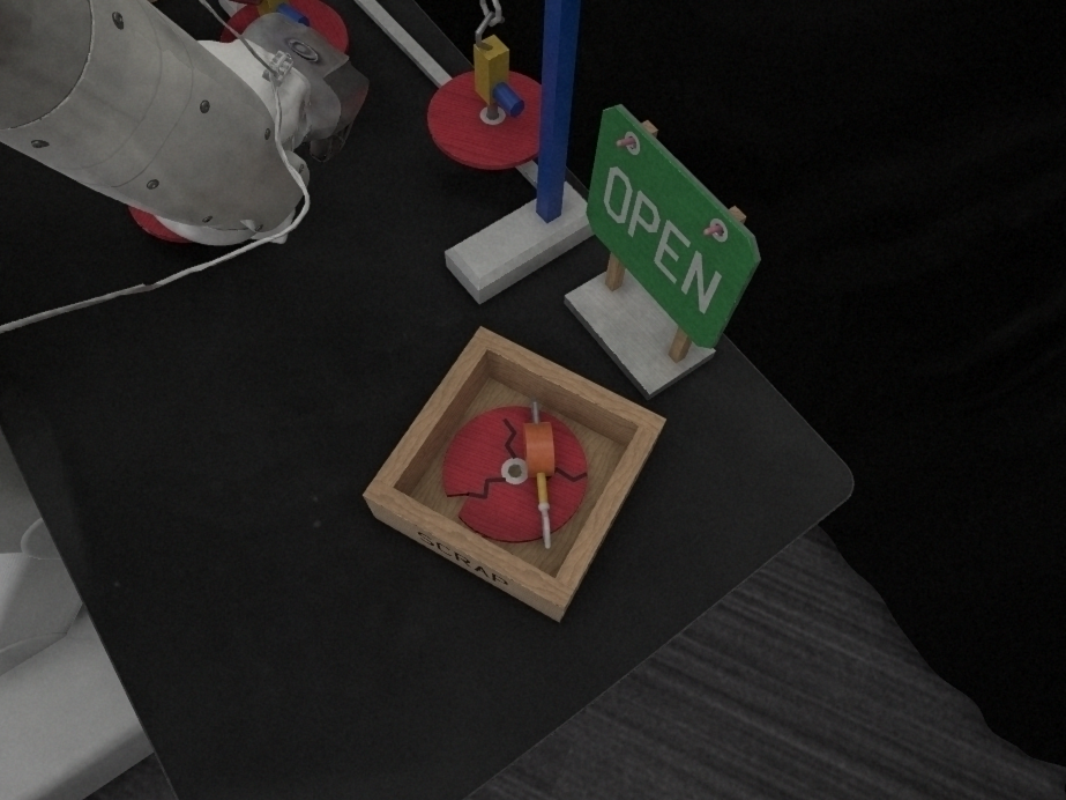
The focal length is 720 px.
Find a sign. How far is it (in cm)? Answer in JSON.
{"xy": [712, 269], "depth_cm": 52.8}
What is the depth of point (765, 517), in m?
0.624
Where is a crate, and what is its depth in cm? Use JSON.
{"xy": [393, 494], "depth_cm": 56.0}
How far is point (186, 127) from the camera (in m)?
0.324
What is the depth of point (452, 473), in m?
0.615
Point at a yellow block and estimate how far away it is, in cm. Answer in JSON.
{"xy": [490, 47], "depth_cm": 61.7}
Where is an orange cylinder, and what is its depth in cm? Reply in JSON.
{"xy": [545, 466], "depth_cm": 58.6}
